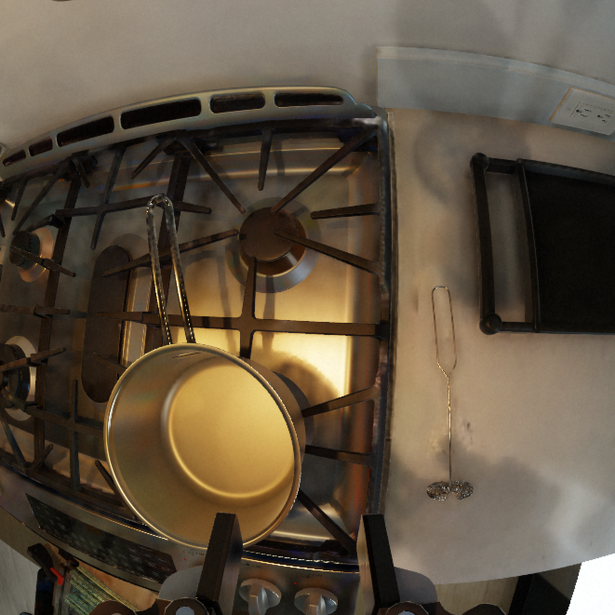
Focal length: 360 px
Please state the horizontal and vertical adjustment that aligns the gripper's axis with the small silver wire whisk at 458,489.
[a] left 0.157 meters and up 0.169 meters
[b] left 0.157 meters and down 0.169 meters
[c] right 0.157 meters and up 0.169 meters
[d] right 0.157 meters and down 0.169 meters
d
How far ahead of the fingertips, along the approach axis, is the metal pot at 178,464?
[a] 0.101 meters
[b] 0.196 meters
b
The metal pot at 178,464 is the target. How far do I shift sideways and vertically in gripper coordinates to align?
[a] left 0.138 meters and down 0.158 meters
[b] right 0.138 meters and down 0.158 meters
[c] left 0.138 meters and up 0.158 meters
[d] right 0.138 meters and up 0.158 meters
a
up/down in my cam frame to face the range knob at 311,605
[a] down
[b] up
a
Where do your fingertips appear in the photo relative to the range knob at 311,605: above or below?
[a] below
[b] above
b
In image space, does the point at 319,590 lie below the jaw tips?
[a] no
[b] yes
b
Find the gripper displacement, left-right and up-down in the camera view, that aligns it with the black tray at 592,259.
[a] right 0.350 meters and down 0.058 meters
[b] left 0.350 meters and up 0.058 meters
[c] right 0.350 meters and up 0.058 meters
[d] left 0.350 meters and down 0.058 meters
c
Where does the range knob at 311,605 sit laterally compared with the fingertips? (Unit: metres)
Right 0.005 meters.
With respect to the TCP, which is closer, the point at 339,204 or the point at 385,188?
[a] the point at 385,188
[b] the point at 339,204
a
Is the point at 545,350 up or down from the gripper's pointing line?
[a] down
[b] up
a
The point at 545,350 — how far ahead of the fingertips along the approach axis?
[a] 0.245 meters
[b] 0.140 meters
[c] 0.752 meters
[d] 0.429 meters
a
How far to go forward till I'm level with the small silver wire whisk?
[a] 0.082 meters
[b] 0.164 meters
b
